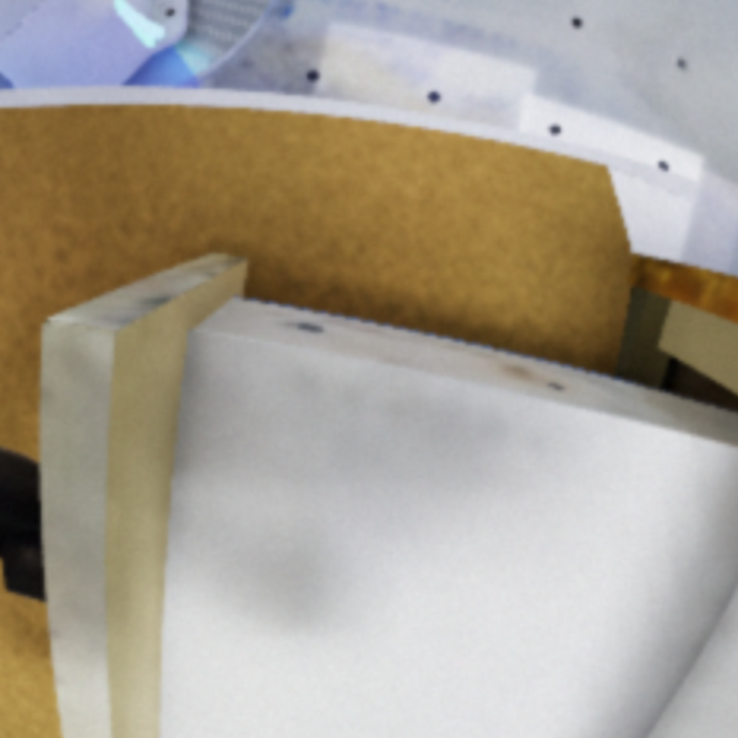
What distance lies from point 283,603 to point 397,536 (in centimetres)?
4.8

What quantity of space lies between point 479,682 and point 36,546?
171 millimetres

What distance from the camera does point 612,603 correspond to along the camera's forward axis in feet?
0.677

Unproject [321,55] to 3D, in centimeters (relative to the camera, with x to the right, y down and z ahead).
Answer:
(-3.4, -24.6, 43.9)

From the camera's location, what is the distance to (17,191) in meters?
0.266

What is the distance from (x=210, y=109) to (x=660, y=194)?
0.380 meters

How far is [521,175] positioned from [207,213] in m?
0.145

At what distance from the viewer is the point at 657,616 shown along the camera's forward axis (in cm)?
20.9

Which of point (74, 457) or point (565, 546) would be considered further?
point (565, 546)

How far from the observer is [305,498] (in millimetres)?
192

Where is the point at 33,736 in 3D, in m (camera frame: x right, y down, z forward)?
(-0.252, 0.270, 0.354)

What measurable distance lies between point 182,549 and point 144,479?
0.054m

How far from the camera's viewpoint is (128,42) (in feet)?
1.239

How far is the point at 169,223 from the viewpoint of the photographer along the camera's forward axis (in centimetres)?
27.4

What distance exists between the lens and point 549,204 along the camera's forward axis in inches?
10.88

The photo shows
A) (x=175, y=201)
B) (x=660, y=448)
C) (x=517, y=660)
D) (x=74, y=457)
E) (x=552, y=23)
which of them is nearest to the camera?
(x=74, y=457)

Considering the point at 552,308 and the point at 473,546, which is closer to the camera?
the point at 473,546

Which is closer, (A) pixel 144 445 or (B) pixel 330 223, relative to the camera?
(A) pixel 144 445

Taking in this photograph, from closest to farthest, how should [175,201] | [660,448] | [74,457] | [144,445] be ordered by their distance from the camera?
[74,457] < [144,445] < [660,448] < [175,201]

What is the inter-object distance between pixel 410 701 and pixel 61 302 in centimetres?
24.5

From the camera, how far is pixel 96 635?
0.132 meters

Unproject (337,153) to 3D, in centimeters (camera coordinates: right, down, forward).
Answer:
(-1.4, -9.8, 26.9)

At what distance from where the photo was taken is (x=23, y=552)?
12.9 centimetres
